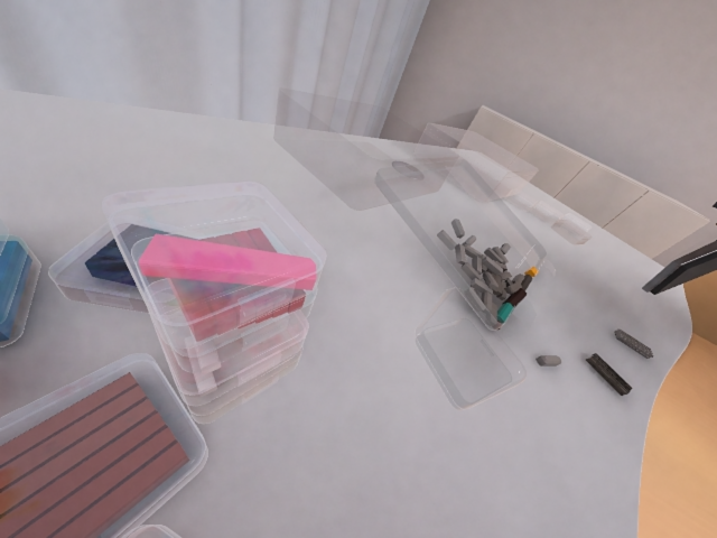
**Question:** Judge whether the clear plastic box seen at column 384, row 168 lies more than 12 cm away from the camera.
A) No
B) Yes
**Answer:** B) Yes

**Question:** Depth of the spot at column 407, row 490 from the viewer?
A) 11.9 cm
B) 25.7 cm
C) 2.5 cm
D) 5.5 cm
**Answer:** A) 11.9 cm

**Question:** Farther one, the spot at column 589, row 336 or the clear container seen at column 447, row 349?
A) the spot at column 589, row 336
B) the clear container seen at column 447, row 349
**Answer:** A) the spot at column 589, row 336

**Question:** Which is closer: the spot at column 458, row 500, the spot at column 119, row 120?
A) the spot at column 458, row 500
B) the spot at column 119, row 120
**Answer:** A) the spot at column 458, row 500

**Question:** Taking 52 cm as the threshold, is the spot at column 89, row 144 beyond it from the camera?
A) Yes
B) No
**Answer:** B) No

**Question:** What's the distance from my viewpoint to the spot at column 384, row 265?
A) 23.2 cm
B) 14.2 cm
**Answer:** A) 23.2 cm

